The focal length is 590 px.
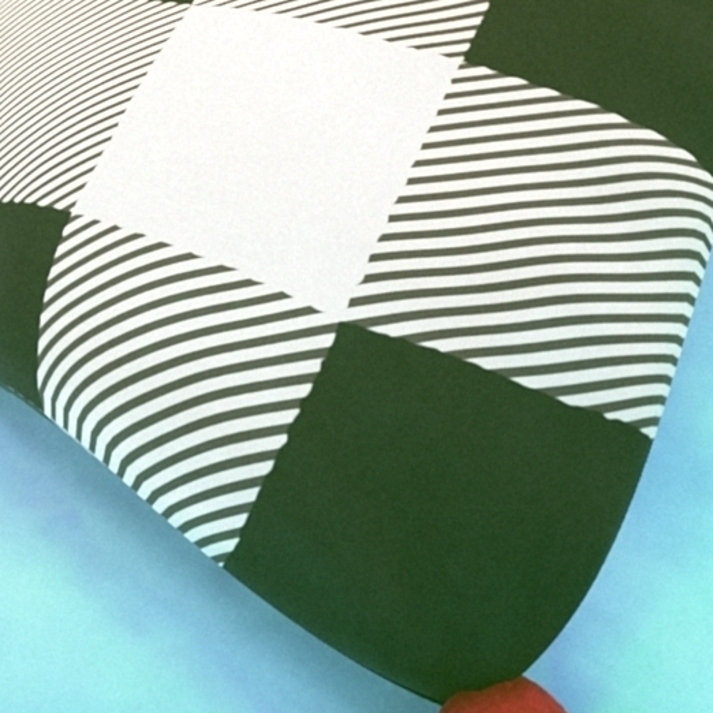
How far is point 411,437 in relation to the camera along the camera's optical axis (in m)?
0.12

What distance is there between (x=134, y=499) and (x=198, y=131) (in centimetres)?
12.7

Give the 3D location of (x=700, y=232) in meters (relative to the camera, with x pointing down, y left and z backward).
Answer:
(-0.028, -0.078, -0.137)

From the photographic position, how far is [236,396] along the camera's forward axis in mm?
120

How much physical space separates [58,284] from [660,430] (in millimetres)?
208

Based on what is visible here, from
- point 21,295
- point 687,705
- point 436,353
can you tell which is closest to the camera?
point 436,353

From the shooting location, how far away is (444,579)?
0.12 metres

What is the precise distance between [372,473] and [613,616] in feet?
0.45

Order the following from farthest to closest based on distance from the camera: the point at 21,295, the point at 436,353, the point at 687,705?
1. the point at 687,705
2. the point at 21,295
3. the point at 436,353

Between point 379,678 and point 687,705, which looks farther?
point 687,705

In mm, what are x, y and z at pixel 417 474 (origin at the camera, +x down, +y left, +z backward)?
(23, -12, -119)

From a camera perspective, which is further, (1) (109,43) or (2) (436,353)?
(1) (109,43)

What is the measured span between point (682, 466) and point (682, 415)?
0.02 meters

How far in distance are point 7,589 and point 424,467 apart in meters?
0.12

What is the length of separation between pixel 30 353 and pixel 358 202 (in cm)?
9.0

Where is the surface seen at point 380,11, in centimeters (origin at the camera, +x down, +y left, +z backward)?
(-8.3, -0.6, -13.9)

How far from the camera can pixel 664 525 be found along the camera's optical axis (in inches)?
8.60

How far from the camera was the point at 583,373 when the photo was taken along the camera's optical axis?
0.12 metres

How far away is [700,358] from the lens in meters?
0.22

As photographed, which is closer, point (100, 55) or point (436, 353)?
point (436, 353)

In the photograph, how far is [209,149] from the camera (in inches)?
5.25

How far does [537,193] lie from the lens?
0.411 ft

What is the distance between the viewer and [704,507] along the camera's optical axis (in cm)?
21.5
